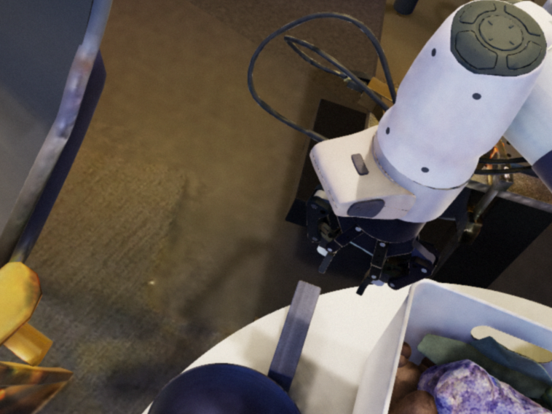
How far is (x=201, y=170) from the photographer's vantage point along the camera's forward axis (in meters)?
2.04

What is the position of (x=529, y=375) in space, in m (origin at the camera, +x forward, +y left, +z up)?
(0.891, -0.288, -0.193)

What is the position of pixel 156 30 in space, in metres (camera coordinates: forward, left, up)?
(2.308, 0.354, 0.521)

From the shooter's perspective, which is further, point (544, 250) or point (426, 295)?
point (544, 250)

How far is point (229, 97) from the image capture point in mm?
2224

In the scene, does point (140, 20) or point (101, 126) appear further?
point (140, 20)

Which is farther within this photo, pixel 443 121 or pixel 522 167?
pixel 522 167

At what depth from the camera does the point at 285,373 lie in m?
0.89

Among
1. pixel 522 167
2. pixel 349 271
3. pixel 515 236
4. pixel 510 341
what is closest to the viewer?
pixel 522 167

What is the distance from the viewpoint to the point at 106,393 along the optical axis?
1.63 m

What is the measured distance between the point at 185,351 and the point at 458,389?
0.99 m

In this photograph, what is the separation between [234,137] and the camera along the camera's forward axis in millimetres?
2141

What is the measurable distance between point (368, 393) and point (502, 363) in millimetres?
159

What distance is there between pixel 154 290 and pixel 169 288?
1.43 inches

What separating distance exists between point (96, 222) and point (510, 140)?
1.38 m

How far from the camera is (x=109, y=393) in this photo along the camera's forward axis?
163.6 cm

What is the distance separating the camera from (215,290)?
6.048 ft

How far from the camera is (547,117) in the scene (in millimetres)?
605

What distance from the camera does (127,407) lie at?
1627 mm

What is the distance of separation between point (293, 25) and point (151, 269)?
1.24 metres

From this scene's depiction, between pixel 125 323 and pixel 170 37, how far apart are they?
0.95 metres

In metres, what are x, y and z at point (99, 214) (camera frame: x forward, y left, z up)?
(1.887, 0.426, -0.018)

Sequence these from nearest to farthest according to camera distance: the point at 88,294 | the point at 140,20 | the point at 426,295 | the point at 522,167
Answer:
the point at 522,167 < the point at 426,295 < the point at 88,294 < the point at 140,20
